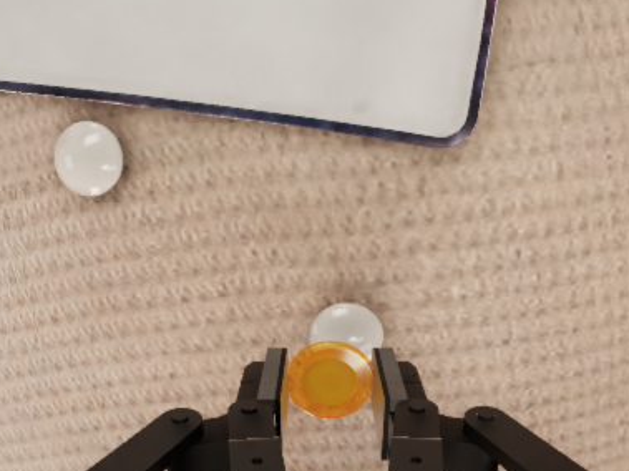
> How far do you reckon the orange token at [334, 392] is from the whitish domed disc at [93, 153], in cm? Round it. Digits only.
12
> Work out how far the orange token at [334, 392] is from the camera's viewpoint. I need it in cm. Round it. Digits only.
20
> Need the farther of point [387, 445] and the whitish domed disc at [93, 153] from the camera.
whitish domed disc at [93, 153]
> What distance is point [555, 345] from the camera at, in cm? Round it. Digits only.
24
> how far away is point [387, 445] from point [42, 314]
I need it in cm. Round it. Digits only.
16
> Distance of point [495, 281] from the lens, in cm? Round it. Digits only.
23
> Estimate the true distance between point [93, 224] and point [58, 158]. I need it in cm. Round it. Digits only.
3
